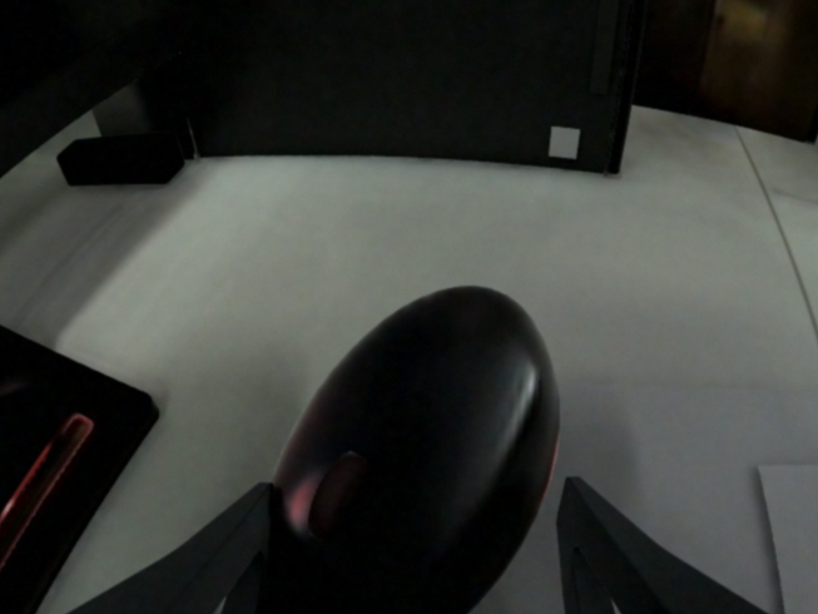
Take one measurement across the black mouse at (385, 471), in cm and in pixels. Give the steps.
Actual span ≈ 5.6 cm
Opposite edges: (295, 424), (523, 543)
Span in pixels = √((523 − 295)² + (543 − 424)²) = 257 px
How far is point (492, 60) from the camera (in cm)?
27.2
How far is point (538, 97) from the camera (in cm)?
28.4
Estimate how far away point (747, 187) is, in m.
0.31
